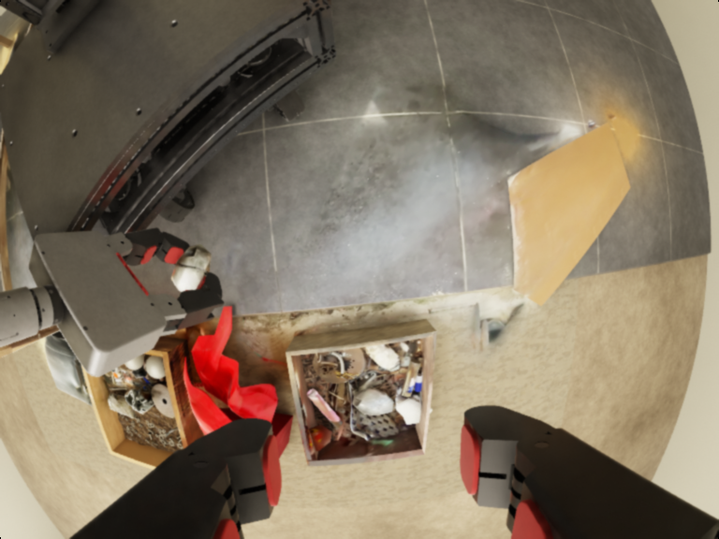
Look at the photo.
The brown perforated disc at (356, 362) has a depth from the camera of 679 millimeters.
Seen from the camera, the point at (131, 138) lies at a depth of 255 millimeters.
The segment joining the point at (460, 347) and the red cloth bag at (227, 387) has a length of 571 millimeters.
